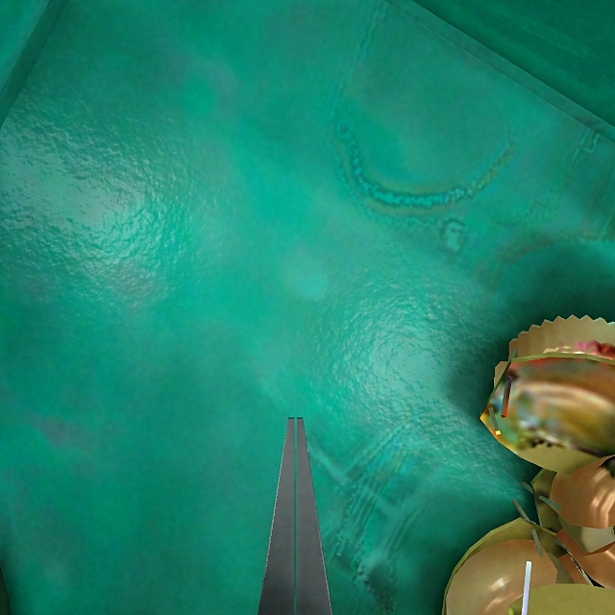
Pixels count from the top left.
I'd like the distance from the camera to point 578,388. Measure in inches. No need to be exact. Depth: 4in.
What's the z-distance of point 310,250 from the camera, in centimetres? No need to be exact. The camera is 13cm from point 310,250.
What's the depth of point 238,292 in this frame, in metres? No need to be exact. 0.13m from the camera.
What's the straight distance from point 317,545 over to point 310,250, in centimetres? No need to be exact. I'd say 6cm.
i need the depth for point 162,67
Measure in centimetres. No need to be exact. It's roughly 13cm from the lens.
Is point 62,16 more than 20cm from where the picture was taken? no
